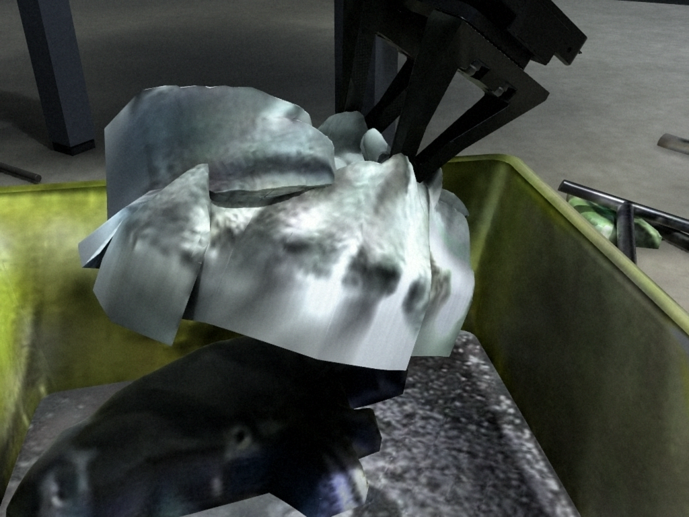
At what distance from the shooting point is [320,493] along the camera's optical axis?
35.3cm

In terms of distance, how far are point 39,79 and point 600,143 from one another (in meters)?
0.752

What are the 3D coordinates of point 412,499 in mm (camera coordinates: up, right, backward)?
(-137, 39, -375)

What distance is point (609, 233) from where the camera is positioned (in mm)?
661

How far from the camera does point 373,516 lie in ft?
1.198

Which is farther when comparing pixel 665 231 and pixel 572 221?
pixel 665 231

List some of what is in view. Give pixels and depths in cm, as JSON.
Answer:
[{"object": "pale grey rag", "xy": [392, 250], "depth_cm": 28.3}]

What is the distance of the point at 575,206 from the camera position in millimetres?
697

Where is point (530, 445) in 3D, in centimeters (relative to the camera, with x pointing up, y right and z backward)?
(-11.6, 11.5, -40.9)

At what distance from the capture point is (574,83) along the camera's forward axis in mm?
1170

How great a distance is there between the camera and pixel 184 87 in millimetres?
282

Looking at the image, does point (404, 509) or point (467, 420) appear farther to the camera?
point (467, 420)

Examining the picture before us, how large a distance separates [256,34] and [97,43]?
0.357m

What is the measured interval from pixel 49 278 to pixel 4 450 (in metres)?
0.107

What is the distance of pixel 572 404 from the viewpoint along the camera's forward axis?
14.53 inches

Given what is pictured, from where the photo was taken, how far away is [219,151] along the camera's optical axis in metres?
0.267

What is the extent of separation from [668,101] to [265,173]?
3.295 feet

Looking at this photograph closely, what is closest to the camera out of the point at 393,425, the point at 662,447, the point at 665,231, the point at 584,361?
the point at 662,447
